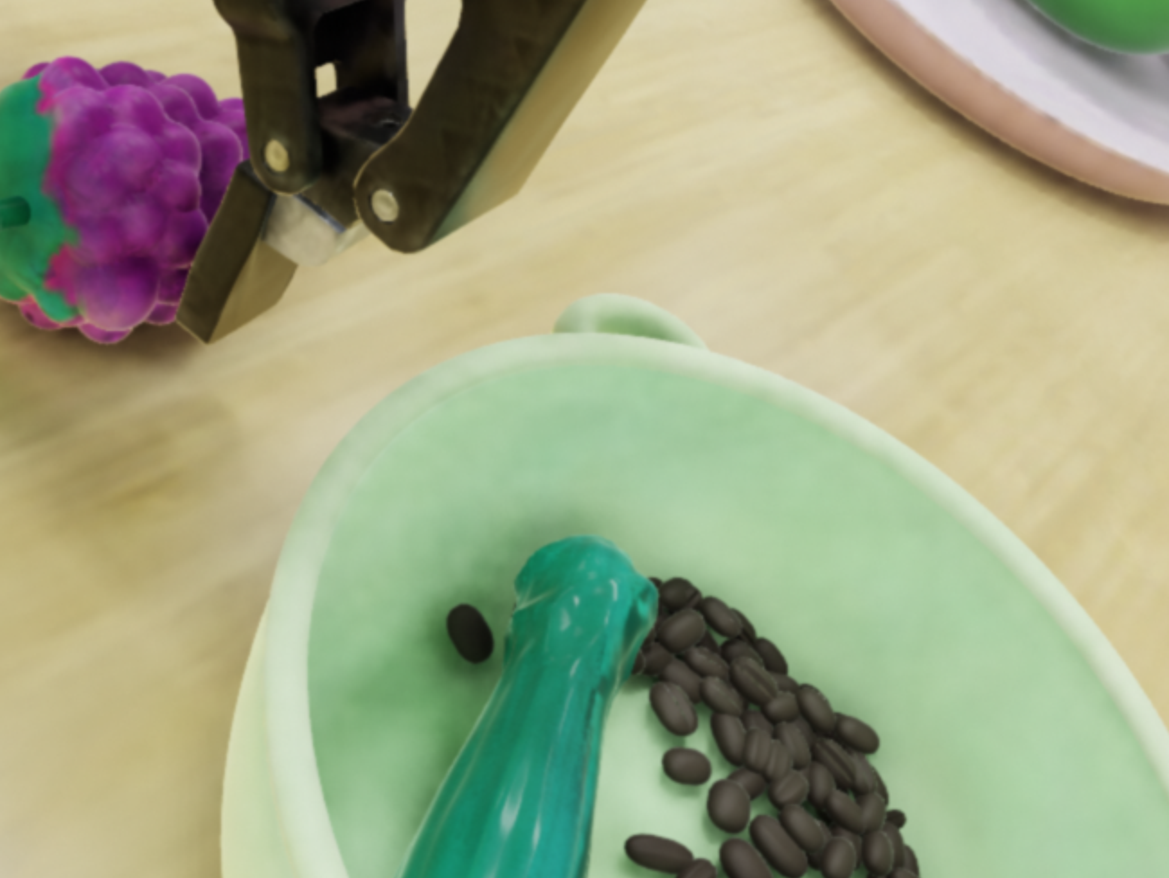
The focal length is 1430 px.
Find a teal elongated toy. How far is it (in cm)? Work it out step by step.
Location: (533, 749)
Endpoints: (433, 799), (591, 838)
Apparent span = sqrt((591 - 433)^2 + (838 - 799)^2) = 163 px
Actual span ≈ 2.4 cm
Distance = focal length * actual span / apparent span = 1430 * 2.4 / 163 = 21.1 cm
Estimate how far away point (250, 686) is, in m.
0.180
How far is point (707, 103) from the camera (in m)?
0.427
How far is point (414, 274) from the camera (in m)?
0.316
